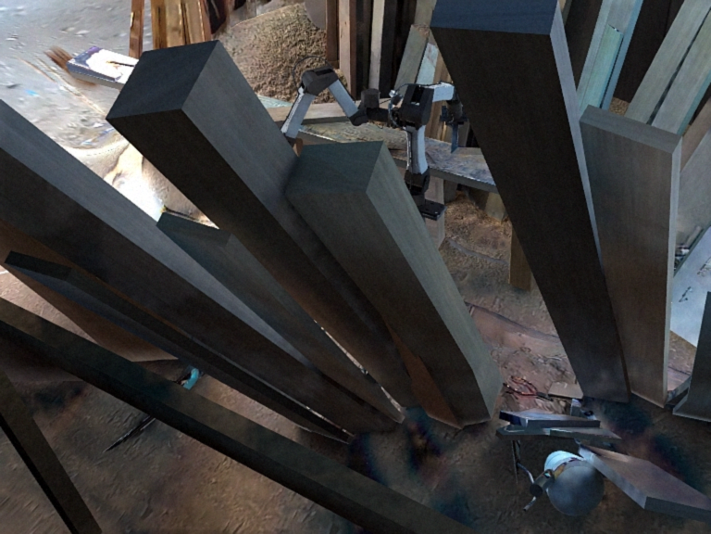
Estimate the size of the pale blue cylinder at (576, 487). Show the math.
Actual size ≈ 18.4 cm
Edge pixels: (544, 468), (599, 501)
Apparent size = sqrt((599 - 544)^2 + (501 - 468)^2) = 64 px
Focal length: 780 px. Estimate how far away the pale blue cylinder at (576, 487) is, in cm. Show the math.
Distance from the camera = focal length * actual size / apparent size = 780 * 18.4 / 64 = 224.2 cm
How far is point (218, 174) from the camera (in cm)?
126.0
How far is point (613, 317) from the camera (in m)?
2.010
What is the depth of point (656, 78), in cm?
293.1
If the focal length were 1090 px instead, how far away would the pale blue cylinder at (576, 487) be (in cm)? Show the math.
Distance from the camera = focal length * actual size / apparent size = 1090 * 18.4 / 64 = 313.4 cm
